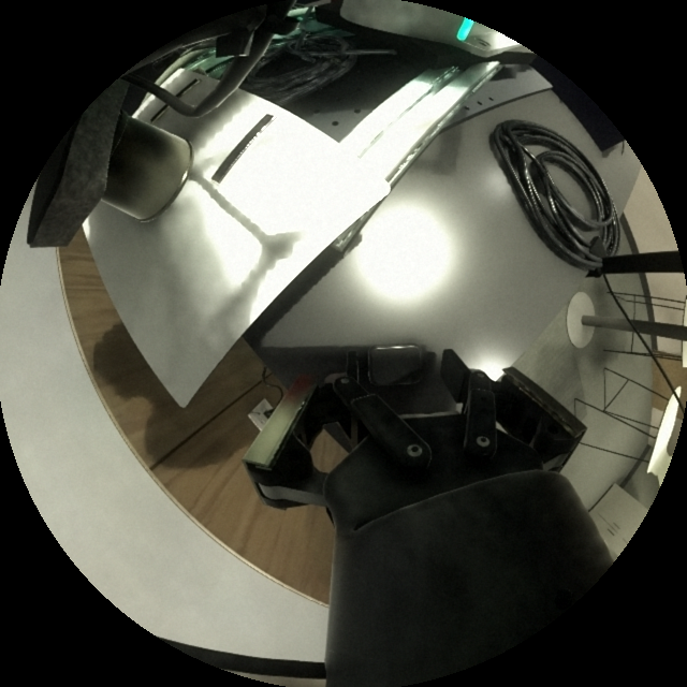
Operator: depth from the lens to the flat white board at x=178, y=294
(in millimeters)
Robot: roughly 129 mm
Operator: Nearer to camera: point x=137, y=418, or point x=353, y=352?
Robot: point x=353, y=352
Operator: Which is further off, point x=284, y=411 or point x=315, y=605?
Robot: point x=315, y=605
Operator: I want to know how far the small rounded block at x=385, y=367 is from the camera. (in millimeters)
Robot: roughly 179 mm
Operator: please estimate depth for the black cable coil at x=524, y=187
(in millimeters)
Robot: roughly 144 mm
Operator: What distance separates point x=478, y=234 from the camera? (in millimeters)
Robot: roughly 165 mm
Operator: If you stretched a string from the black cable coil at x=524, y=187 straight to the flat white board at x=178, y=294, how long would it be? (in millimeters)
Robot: roughly 298 mm
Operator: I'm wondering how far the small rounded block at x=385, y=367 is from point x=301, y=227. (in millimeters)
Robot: roughly 116 mm
